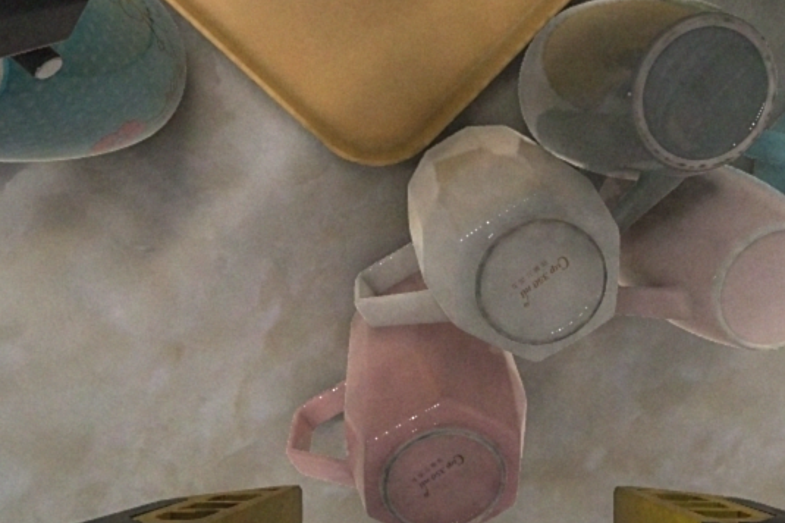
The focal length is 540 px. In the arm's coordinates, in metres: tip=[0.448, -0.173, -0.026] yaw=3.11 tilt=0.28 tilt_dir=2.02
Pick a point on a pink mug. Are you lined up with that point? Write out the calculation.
Pink mug: pixel (414, 432)
Spot straight below the gripper: (444, 434)
Offset right in the image ≈ -0.011 m
Offset up in the image ≈ 0.002 m
Image right, in the arm's axes = (cos(yaw), sin(yaw)) = (cos(3.11), sin(3.11)) = (-1.000, 0.032)
Image up, in the arm's axes = (-sin(yaw), cos(yaw)) = (-0.032, -1.000)
Move = offset right * image right + offset up * image up = -0.011 * (-1.000, 0.032) + 0.002 * (-0.032, -1.000) = (0.011, -0.002) m
New position = tip + move = (0.448, -0.173) + (0.011, -0.002) = (0.459, -0.175) m
Distance to move = sqrt(0.011^2 + (-0.002)^2) = 0.011 m
Lined up (within 0.02 m)? 0.011 < 0.02, so yes
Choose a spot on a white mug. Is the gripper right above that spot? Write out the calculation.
White mug: pixel (499, 206)
Spot straight below the gripper: (444, 434)
Offset right in the image ≈ 0.019 m
Offset up in the image ≈ 0.082 m
Image right, in the arm's axes = (cos(yaw), sin(yaw)) = (cos(3.11), sin(3.11)) = (-1.000, 0.032)
Image up, in the arm's axes = (-sin(yaw), cos(yaw)) = (-0.032, -1.000)
Move = offset right * image right + offset up * image up = 0.019 * (-1.000, 0.032) + 0.082 * (-0.032, -1.000) = (-0.022, -0.081) m
New position = tip + move = (0.448, -0.173) + (-0.022, -0.081) = (0.426, -0.254) m
Distance to move = sqrt((-0.022)^2 + (-0.081)^2) = 0.084 m
Lined up (within 0.02 m)? 0.084 >= 0.02, so no
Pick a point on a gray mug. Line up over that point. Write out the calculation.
Gray mug: pixel (600, 87)
Spot straight below the gripper: (444, 434)
Offset right in the image ≈ 0.059 m
Offset up in the image ≈ 0.119 m
Image right, in the arm's axes = (cos(yaw), sin(yaw)) = (cos(3.11), sin(3.11)) = (-1.000, 0.032)
Image up, in the arm's axes = (-sin(yaw), cos(yaw)) = (-0.032, -1.000)
Move = offset right * image right + offset up * image up = 0.059 * (-1.000, 0.032) + 0.119 * (-0.032, -1.000) = (-0.063, -0.117) m
New position = tip + move = (0.448, -0.173) + (-0.063, -0.117) = (0.385, -0.290) m
Distance to move = sqrt((-0.063)^2 + (-0.117)^2) = 0.133 m
Lined up before moving (within 0.02 m)? 0.133 >= 0.02, so no
